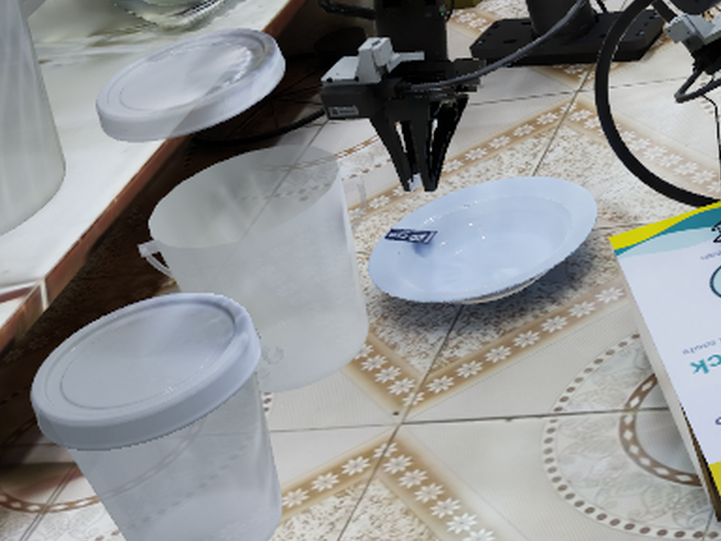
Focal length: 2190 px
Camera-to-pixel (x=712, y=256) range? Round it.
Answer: Approx. 158 cm
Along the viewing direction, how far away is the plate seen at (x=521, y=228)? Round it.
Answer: Approx. 190 cm
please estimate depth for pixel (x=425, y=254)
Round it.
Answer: Approx. 190 cm
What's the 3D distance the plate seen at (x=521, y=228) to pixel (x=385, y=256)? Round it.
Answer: Approx. 12 cm
